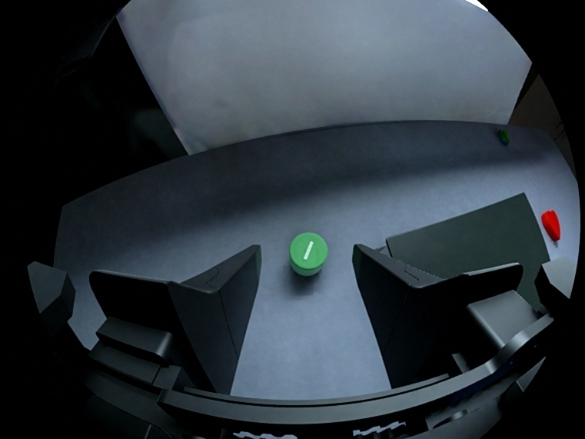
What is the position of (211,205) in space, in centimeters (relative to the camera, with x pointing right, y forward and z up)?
(-8.0, 20.5, 1.4)

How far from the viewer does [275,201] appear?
0.205m

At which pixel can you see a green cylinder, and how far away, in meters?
(301, 254), 0.155 meters

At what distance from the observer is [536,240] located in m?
0.144

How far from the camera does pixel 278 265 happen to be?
180 mm

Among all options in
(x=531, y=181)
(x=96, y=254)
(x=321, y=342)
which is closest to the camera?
(x=321, y=342)

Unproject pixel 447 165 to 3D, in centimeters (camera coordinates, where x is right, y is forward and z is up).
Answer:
(19.9, 22.5, 6.9)

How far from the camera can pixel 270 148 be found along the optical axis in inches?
9.17

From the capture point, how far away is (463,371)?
30mm

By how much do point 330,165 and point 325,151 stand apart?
0.021 metres

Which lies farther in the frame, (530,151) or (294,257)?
(530,151)

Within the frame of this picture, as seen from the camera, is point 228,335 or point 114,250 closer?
point 228,335

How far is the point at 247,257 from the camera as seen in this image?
8.7cm

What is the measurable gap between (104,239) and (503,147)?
629 mm

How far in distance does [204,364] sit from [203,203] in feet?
0.595

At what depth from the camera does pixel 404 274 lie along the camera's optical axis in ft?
0.218

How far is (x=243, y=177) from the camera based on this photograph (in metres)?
0.218

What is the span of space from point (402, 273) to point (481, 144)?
13.92 inches
